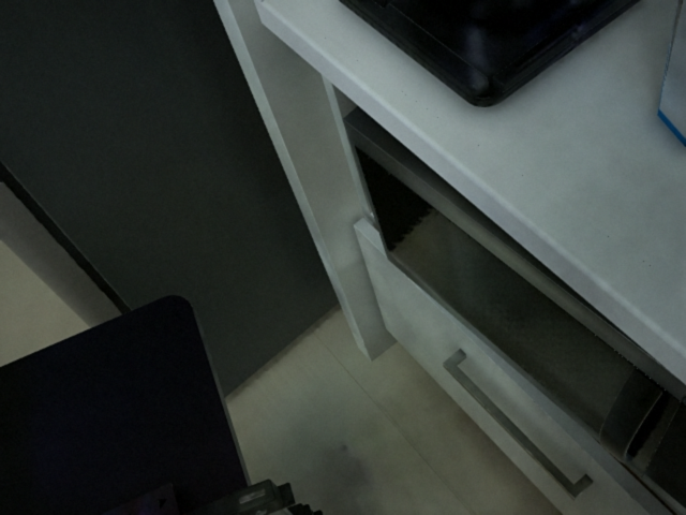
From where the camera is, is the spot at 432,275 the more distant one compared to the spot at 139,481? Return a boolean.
true

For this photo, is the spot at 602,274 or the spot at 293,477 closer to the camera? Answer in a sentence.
For the spot at 602,274 versus the spot at 293,477, closer to the camera is the spot at 602,274.

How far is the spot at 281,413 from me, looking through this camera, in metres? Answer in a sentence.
The spot at 281,413 is at a depth of 1.47 meters.

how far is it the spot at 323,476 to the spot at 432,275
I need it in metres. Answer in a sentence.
In the real scene, the spot at 323,476 and the spot at 432,275 are separated by 0.61 meters, point to point.

